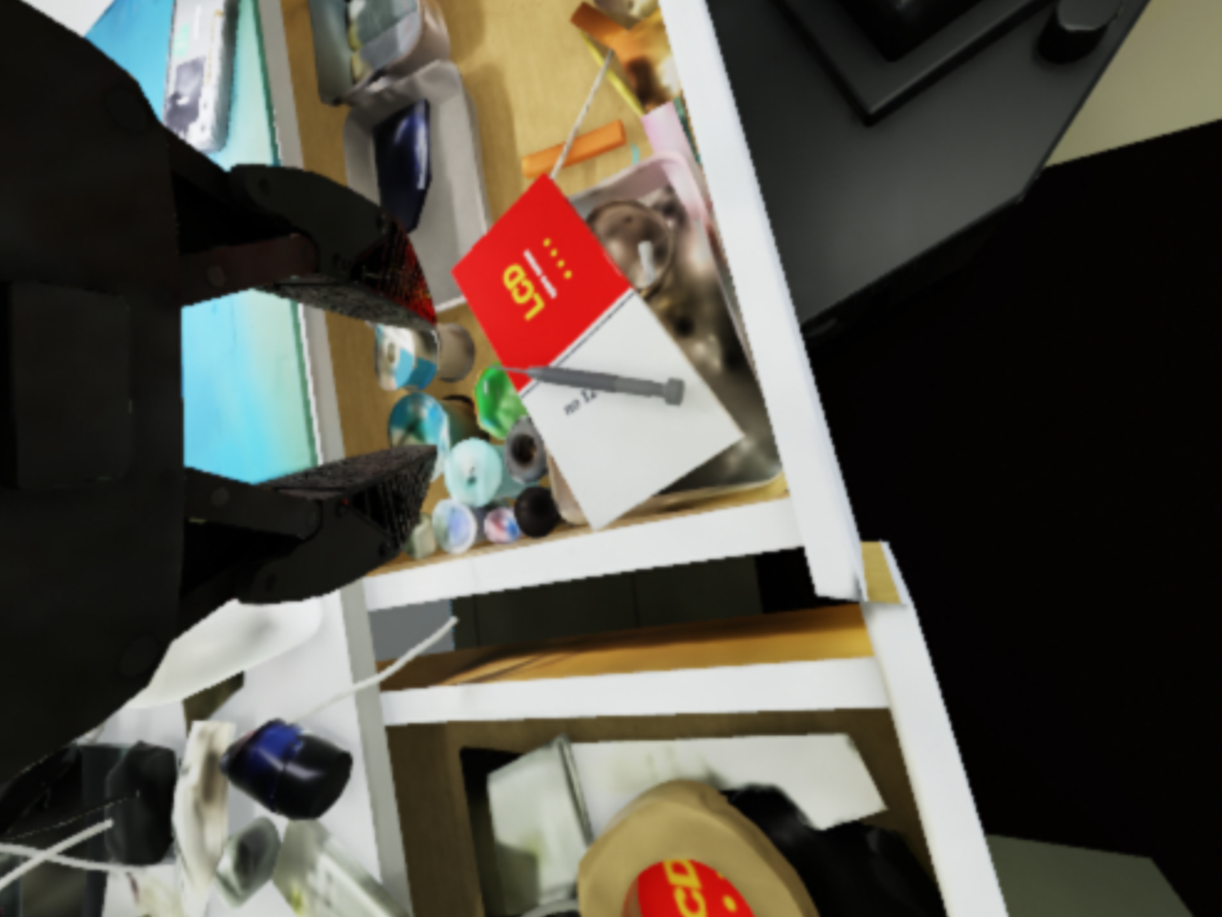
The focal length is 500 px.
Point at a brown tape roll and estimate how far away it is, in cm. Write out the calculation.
Position in the image: (612, 858)
Endpoints: (578, 888), (804, 888)
Apparent size = 804 - 578 = 226 px
True size: about 12.0 cm
Distance from the camera = focal length * true size / apparent size = 500 * 12.0 / 226 = 26.5 cm
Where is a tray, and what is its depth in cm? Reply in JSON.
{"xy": [331, 68], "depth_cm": 40.4}
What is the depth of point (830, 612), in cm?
25.5
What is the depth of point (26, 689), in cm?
5.1
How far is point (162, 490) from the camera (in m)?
0.065
